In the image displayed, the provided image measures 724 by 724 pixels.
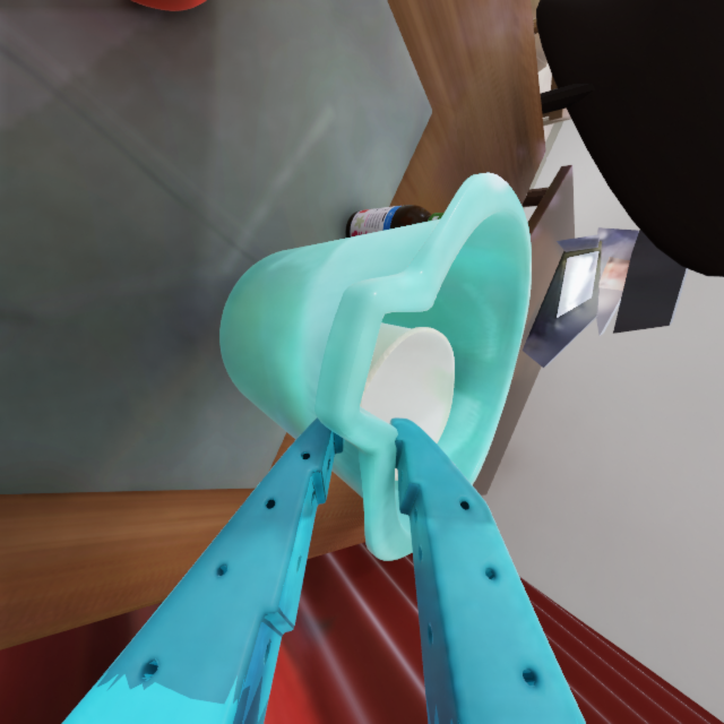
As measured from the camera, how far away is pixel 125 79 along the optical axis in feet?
0.437

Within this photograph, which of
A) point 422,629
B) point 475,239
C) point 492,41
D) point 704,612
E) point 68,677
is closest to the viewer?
point 422,629

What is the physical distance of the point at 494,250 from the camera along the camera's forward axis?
11.6 centimetres

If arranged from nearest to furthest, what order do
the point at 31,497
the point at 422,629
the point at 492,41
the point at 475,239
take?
the point at 422,629
the point at 475,239
the point at 31,497
the point at 492,41

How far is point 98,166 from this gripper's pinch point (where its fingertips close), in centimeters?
18.8

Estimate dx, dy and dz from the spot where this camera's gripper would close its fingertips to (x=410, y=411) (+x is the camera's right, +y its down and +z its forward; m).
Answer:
(0.014, 0.013, 0.085)

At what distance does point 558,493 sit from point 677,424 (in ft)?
1.949

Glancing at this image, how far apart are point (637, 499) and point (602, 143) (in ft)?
4.932

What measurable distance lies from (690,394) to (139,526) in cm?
196.0

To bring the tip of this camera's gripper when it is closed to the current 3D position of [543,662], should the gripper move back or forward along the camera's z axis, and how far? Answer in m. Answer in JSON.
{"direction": "back", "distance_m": 0.037}

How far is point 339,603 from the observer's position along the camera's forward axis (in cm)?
67.1

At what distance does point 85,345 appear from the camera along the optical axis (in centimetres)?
15.0

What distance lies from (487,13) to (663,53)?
1.093 ft

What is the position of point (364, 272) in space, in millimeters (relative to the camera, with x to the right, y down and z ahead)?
(1, -25, 79)

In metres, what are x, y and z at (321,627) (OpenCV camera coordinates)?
(-0.087, 0.575, 0.607)

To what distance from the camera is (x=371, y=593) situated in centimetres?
77.2

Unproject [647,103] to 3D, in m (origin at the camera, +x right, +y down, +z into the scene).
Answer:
(0.438, -0.396, 0.429)

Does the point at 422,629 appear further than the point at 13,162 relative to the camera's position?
No

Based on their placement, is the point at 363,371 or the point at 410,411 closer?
the point at 363,371

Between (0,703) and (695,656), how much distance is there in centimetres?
193.6

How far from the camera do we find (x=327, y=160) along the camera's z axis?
0.214 meters

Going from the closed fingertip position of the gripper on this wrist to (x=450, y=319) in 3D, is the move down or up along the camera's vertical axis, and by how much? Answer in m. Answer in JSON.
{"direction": "up", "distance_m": 0.038}

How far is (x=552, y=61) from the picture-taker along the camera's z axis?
49.0cm

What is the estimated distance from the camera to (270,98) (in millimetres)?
177

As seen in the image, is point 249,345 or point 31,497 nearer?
point 249,345

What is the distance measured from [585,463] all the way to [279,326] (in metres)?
1.808

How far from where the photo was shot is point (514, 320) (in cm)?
14.0
